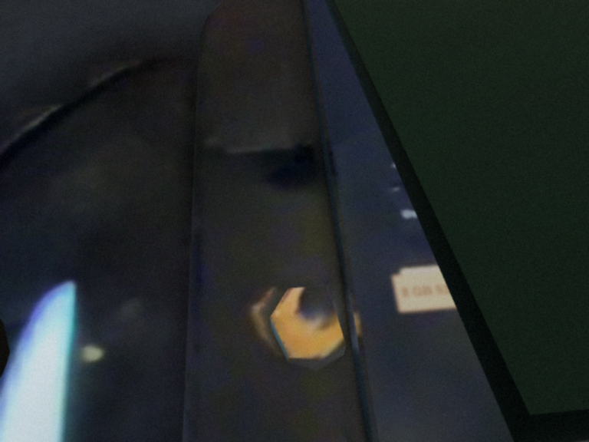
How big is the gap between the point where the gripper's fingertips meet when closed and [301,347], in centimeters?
8.3

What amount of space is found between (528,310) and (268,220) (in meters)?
0.134

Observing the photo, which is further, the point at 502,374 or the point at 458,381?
the point at 458,381

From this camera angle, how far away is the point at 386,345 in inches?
6.32

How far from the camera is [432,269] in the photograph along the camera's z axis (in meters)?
0.172

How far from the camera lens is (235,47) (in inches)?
9.26

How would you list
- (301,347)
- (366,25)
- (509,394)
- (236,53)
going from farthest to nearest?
(236,53) → (301,347) → (366,25) → (509,394)

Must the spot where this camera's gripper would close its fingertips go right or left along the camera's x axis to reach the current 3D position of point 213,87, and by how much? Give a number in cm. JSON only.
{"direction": "left", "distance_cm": 3.0}

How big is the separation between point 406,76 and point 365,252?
68 mm

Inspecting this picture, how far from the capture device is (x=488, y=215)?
0.082m

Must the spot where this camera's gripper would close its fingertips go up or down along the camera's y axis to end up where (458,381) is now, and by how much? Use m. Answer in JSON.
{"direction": "down", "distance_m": 0.024}

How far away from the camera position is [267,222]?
19.6 cm

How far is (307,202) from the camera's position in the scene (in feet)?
0.656

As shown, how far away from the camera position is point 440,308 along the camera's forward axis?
16.6 centimetres

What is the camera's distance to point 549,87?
0.371 feet

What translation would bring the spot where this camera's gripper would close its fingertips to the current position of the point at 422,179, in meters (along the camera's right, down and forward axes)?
(0.021, -0.026, 0.007)

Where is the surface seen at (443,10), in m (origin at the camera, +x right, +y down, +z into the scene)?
(0.038, -0.054, 0.149)

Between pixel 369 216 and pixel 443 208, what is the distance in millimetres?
97

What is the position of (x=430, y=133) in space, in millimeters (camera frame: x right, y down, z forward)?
(24, -15, 101)

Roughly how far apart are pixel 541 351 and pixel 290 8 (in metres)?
0.213

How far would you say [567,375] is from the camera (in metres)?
0.061

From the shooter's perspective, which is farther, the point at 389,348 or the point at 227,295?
the point at 227,295

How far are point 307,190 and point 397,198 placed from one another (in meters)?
0.034

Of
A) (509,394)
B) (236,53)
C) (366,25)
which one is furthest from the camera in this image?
(236,53)

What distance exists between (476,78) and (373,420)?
89 mm

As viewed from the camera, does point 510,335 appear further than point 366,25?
No

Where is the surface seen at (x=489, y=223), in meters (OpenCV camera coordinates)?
(0.027, 0.000, 0.081)
